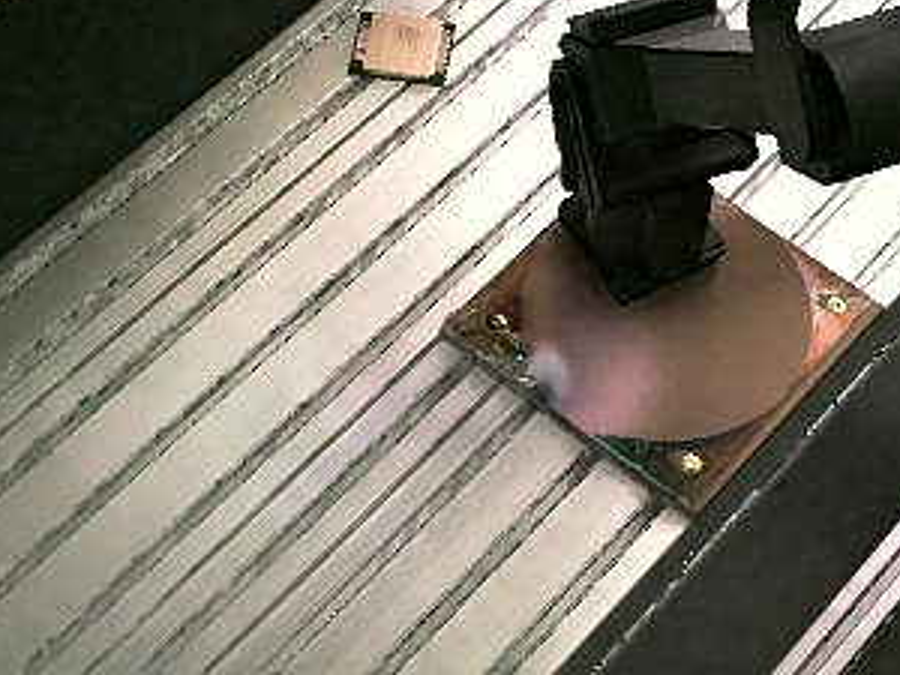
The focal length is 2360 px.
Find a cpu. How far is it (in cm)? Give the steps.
Location: (415, 49)
Edge pixels: (354, 41), (449, 53)
Apparent span = √((449 - 354)² + (53 - 41)²) = 96 px
Physical span ≈ 5.2 cm
Depth = focal length × physical span / apparent span = 2360 × 5.2 / 96 = 127.8 cm
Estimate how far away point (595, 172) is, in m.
1.10
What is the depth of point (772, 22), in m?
0.85
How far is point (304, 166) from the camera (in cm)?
122.7
